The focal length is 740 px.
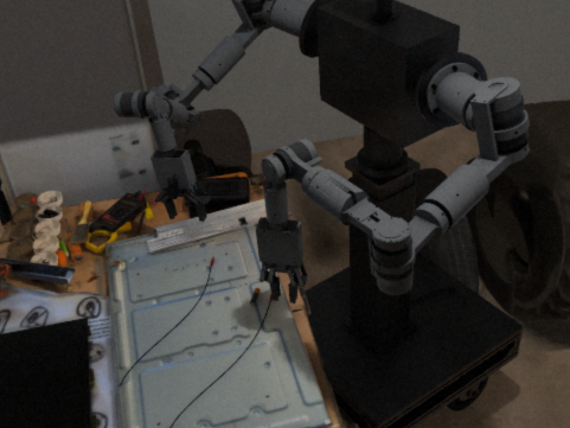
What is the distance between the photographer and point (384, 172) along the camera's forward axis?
1.955 meters

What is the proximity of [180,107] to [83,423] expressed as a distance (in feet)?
2.687

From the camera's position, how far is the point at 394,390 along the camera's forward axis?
2.206 metres

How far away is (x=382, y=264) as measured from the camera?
131.3 centimetres

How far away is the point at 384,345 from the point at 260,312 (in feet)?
2.240

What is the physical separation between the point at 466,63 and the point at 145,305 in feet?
3.123

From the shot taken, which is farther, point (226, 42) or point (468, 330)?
point (468, 330)

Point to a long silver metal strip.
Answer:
(171, 234)

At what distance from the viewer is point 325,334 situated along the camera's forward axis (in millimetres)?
2396

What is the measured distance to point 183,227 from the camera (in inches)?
80.38

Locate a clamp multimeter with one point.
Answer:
(128, 203)

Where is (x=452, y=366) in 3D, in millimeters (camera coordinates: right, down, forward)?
(505, 463, 2263)

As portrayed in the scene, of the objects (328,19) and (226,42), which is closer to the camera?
(328,19)

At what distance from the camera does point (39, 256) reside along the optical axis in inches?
78.77

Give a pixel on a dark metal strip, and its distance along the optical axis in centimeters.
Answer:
[61,275], 189.6 centimeters

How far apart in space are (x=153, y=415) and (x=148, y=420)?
0.048ft

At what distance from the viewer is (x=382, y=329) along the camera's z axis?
229.3 centimetres

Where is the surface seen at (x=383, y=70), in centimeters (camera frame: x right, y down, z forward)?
(22.6, -33.0, 171.8)

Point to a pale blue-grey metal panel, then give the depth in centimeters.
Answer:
(261, 384), 161.4 centimeters

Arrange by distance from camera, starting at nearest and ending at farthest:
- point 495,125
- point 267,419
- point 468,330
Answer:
point 495,125 < point 267,419 < point 468,330

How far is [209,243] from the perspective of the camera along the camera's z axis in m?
2.000
